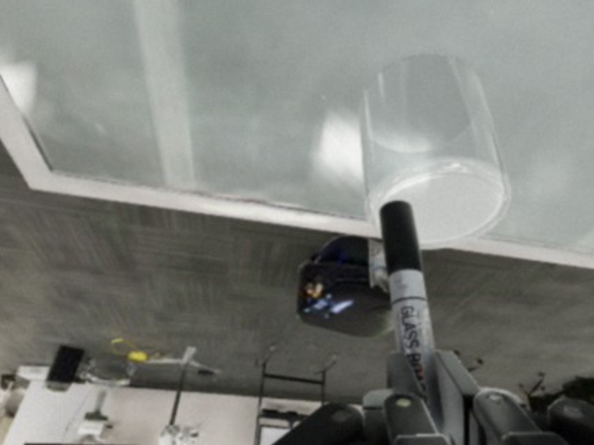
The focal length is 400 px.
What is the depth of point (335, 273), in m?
2.127
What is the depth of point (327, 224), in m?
0.378
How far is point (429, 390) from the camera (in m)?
0.150
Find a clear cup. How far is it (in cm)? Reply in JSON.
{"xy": [445, 152], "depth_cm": 18.8}
